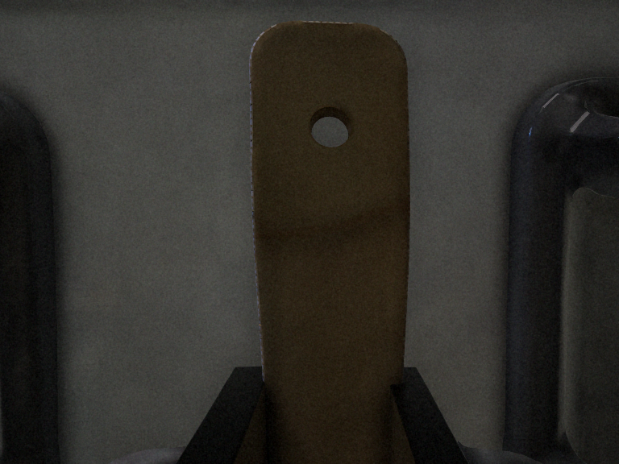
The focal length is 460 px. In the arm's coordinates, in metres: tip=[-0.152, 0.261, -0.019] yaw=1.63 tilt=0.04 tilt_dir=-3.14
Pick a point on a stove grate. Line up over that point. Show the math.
Stove grate: pixel (2, 168)
Going straight down, the gripper lands at: (327, 345)
Offset right in the image ~ -0.091 m
Offset up in the image ~ 0.053 m
Image right, in the arm's axes = (cos(yaw), sin(yaw)) = (cos(1.63), sin(1.63)) = (-0.059, 0.998)
Image up, in the arm's axes = (-sin(yaw), cos(yaw)) = (-0.998, -0.059)
Move = offset right * image right + offset up * image up = -0.091 * (-0.059, 0.998) + 0.053 * (-0.998, -0.059) = (-0.048, -0.094) m
Target = tip + move = (-0.152, 0.261) + (-0.048, -0.094) = (-0.200, 0.167) m
Length of the move = sqrt((-0.048)**2 + (-0.094)**2) = 0.106 m
Lined up to begin with (within 0.02 m)? 0.106 >= 0.02, so no
